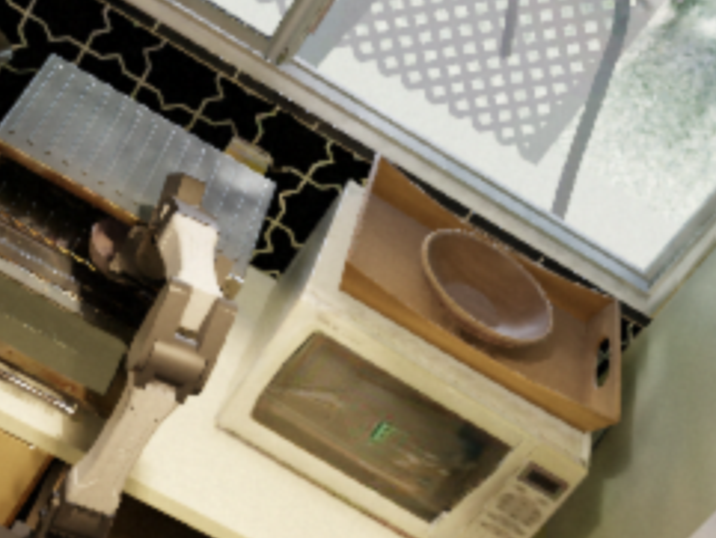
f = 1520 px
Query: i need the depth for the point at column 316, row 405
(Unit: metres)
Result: 2.32 m
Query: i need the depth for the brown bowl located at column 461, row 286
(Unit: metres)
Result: 2.47 m
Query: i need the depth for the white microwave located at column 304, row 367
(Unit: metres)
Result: 2.29 m
